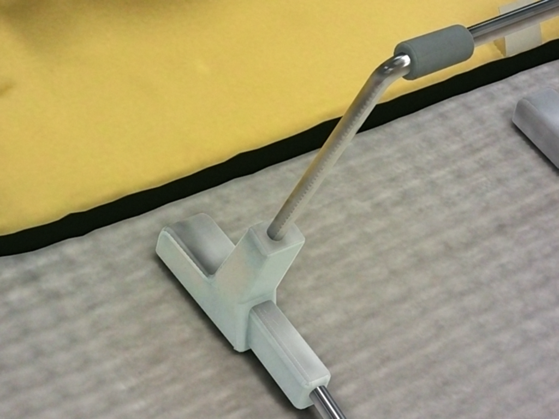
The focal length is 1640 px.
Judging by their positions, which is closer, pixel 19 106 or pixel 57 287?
pixel 57 287

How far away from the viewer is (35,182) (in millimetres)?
495

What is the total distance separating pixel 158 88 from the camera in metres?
0.53

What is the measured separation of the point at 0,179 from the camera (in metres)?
0.49

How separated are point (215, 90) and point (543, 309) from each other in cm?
12.9

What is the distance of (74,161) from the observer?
1.652 ft

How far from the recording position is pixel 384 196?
52.6 cm

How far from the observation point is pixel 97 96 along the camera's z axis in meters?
0.53

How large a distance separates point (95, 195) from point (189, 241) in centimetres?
3.9

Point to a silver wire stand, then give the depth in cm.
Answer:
(239, 277), 45.3 cm

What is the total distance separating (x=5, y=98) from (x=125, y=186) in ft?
0.16

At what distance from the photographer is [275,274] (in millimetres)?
454

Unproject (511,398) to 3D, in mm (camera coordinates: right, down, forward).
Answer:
(68, 55, 479)

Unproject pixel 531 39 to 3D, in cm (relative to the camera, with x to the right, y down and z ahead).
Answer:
(9.1, -6.1, 59.0)

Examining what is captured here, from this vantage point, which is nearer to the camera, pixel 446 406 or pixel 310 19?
pixel 446 406

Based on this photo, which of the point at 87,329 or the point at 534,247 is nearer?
the point at 87,329

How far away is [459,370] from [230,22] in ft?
0.51

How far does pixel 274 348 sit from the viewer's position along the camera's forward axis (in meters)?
0.46
